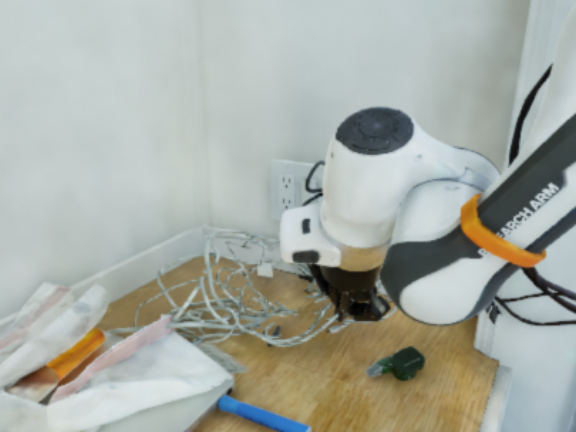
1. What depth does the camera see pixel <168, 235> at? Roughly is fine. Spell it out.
One hundred one centimetres
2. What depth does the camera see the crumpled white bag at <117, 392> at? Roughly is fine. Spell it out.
Fifty-nine centimetres
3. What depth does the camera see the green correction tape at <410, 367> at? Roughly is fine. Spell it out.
Sixty-eight centimetres
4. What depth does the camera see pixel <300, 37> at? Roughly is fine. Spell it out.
Eighty-seven centimetres
